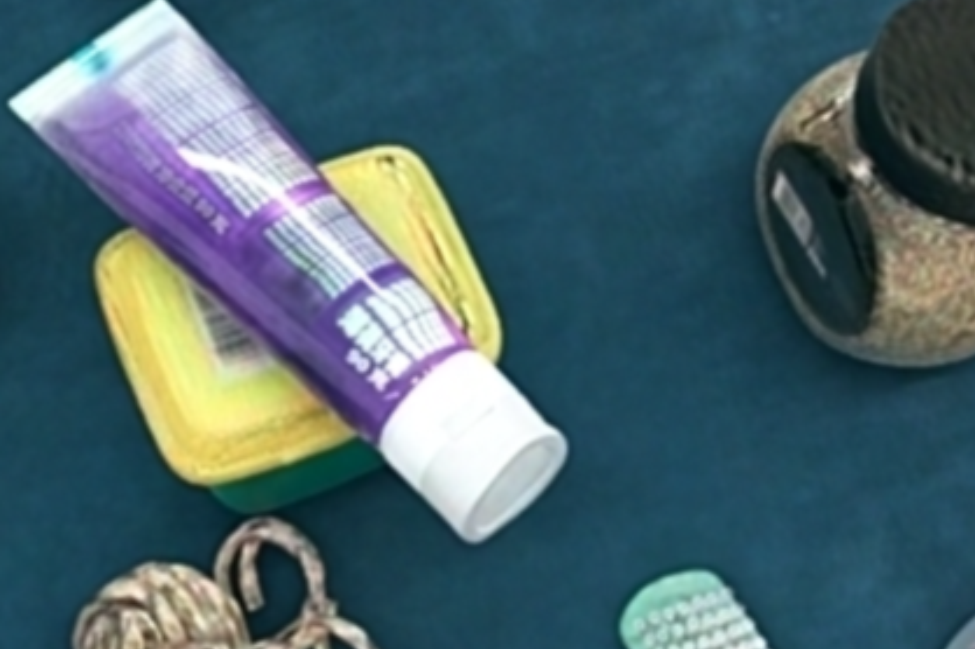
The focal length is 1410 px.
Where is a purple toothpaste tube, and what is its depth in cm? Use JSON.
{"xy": [327, 262], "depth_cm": 32.8}
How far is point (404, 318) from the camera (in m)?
0.323
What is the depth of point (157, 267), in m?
0.353
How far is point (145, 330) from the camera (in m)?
0.348
